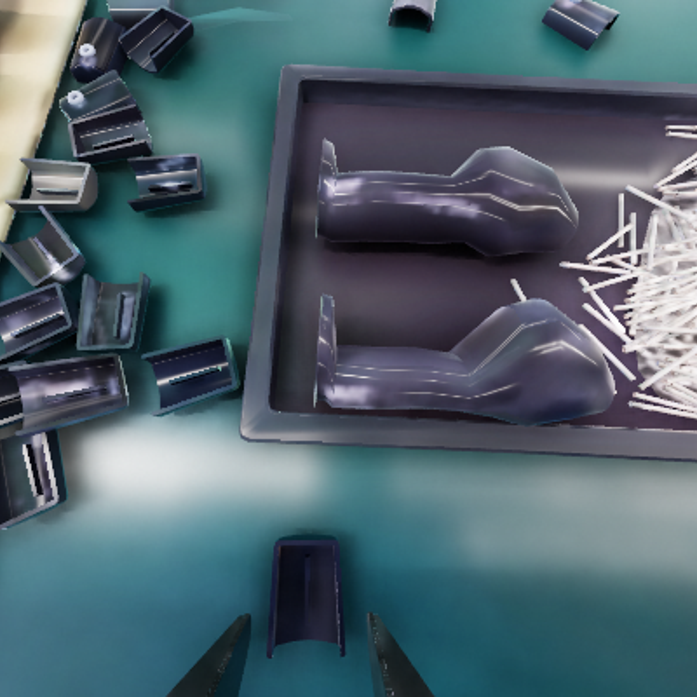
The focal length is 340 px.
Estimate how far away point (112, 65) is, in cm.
15.2
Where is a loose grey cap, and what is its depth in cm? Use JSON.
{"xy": [74, 178], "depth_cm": 13.7}
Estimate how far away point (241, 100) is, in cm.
15.4
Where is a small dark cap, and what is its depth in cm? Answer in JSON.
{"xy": [297, 607], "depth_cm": 9.9}
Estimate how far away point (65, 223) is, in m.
0.136
